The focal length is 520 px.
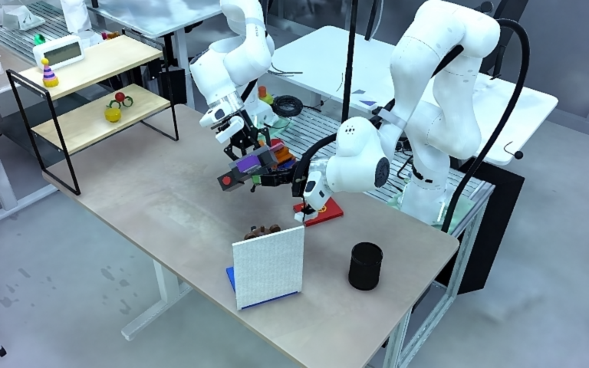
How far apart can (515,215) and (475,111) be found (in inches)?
38.24

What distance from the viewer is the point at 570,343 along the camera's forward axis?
2231 mm

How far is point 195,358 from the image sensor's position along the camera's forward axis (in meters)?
2.133

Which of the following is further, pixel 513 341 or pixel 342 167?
pixel 513 341

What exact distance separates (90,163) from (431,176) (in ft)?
3.643

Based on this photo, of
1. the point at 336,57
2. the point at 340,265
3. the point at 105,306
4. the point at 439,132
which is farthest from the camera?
the point at 336,57

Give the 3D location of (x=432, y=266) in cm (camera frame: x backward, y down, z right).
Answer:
(-140.3, 22.3, 37.2)

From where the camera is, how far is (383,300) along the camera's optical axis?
1309mm

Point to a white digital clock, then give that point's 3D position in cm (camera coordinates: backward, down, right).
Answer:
(68, 48), at (-152.2, -39.7, -66.2)

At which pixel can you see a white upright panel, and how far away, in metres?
(269, 280), 1.249 metres

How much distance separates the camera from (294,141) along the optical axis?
211.4 centimetres

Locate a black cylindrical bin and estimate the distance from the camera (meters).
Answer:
(367, 275), 1.295 meters

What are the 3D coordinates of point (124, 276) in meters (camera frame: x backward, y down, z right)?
(-2.468, 0.440, -0.808)

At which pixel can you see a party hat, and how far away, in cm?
(47, 77), 141.8 cm

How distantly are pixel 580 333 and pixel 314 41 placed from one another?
73.23 inches

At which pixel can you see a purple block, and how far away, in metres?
(251, 160), 1.268 metres

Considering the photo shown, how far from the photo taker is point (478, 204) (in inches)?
71.52

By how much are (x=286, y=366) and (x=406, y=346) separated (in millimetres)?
491

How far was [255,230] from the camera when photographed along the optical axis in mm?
1224

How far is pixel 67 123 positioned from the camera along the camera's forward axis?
5.329 ft

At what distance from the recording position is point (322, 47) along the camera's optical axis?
8.678 feet

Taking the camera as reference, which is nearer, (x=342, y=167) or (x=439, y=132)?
(x=342, y=167)
